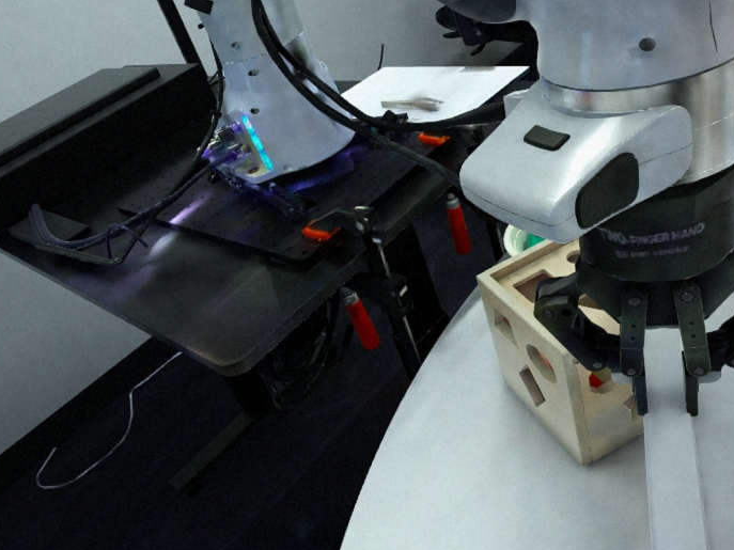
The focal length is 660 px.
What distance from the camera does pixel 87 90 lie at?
1.302 meters

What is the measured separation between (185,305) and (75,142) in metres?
0.571

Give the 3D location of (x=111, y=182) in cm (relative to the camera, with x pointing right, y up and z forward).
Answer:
(-44.7, 16.3, 116.1)

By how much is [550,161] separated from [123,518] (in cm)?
177.7

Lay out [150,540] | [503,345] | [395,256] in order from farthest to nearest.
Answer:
[150,540], [395,256], [503,345]

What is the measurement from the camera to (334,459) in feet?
5.490

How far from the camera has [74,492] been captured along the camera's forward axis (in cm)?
187.2

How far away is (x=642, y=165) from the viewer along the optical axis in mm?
255

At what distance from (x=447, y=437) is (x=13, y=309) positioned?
1640mm

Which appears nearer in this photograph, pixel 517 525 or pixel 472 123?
pixel 472 123

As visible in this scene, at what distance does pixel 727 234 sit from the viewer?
0.297 meters

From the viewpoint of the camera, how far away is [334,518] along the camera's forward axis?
5.023 ft

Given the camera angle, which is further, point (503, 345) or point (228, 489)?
point (228, 489)

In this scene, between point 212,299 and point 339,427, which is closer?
point 212,299

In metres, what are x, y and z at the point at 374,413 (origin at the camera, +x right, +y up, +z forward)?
(0.020, -0.373, 1.759)

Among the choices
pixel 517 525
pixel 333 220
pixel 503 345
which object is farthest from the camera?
pixel 333 220

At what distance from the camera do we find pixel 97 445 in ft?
6.580

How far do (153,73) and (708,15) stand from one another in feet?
3.944

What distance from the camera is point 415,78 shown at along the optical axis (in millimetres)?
1077

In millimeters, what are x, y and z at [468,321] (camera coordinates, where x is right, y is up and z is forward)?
(122, -57, 787)

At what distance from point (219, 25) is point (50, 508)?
63.80 inches

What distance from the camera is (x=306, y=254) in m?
0.721

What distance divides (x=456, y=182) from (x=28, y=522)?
1924 millimetres
